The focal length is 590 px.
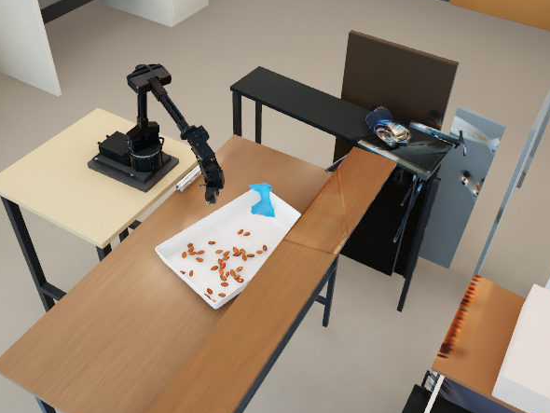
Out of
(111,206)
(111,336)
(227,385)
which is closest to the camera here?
(227,385)

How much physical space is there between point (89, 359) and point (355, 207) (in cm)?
74.0

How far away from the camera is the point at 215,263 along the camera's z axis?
1.53 meters

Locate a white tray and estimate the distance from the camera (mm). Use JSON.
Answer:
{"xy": [255, 212], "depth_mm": 1674}

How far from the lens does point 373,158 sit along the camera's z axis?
1.68 m

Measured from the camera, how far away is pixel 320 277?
136.0 centimetres

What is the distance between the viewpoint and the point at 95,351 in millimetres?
1340

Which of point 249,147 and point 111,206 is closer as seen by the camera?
point 111,206

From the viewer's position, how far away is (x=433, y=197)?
1.93m

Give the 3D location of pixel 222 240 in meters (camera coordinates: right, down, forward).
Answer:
(-0.142, 0.090, 1.594)

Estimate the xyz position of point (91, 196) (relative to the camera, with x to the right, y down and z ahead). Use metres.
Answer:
(-0.542, -0.031, 1.759)

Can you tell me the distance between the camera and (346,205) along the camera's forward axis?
1.54m

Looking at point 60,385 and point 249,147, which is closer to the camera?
point 60,385

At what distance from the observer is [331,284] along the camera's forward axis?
2.12 meters

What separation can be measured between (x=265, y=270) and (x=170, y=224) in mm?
389

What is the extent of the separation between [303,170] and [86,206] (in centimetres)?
65.3

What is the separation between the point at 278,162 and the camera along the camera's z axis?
184.1cm

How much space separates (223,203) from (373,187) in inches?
17.02
